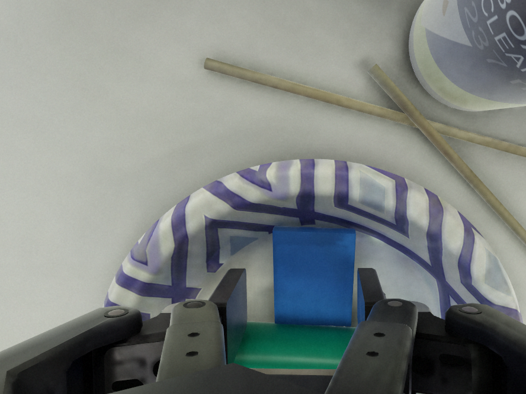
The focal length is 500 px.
delta to the wooden skewer at 497,206 (gripper frame):
right by 3.0 inches, up by 1.2 inches, forward by 0.7 inches
sideways offset of the spot at pixel 411,87 from fingertips:
right by 1.7 inches
the spot at pixel 57,13 lateral offset from jaws:
left by 3.8 inches
gripper line-up move for the spot at pixel 248,22:
left by 0.8 inches, up by 4.0 inches
